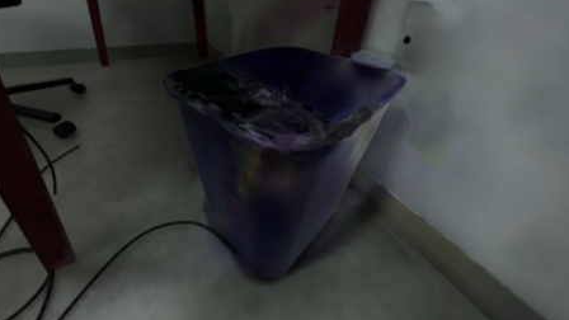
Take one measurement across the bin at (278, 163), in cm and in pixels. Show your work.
True size ≈ 36.4 cm
Edges: (200, 183), (382, 117)
Apparent size = √((382 - 200)² + (183 - 117)²) = 194 px
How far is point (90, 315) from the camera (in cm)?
42.6
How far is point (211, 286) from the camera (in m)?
0.473
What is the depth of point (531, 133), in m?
0.348
